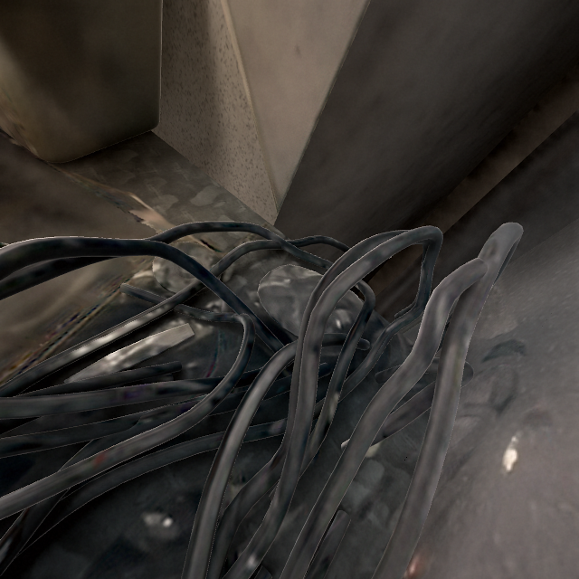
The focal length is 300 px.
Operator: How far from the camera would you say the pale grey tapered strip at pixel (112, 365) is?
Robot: 17.2 cm.
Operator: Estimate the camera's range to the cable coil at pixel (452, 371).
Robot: 11.3 cm.
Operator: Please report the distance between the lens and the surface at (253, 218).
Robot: 27.9 cm.
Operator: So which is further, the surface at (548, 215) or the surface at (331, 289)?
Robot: The surface at (548, 215).
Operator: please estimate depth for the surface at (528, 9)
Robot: 29.8 cm.
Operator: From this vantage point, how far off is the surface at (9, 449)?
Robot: 10.4 cm.
